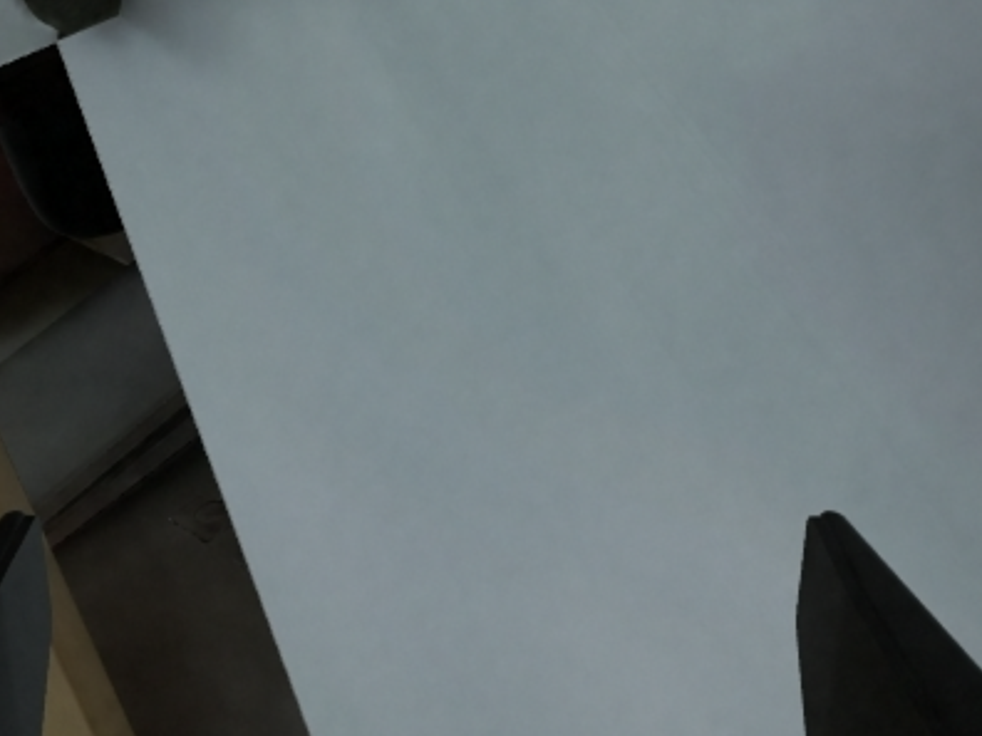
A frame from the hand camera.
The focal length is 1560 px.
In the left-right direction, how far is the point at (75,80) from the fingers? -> Maybe 4.4 inches left.
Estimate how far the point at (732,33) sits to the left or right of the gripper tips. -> For the point at (732,33): 2.2 inches right.
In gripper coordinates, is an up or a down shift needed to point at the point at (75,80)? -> The gripper should go down.
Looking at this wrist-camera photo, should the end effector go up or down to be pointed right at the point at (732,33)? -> Up in the wrist-cam view.
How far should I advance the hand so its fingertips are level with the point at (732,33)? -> Around 6.7 inches forward.
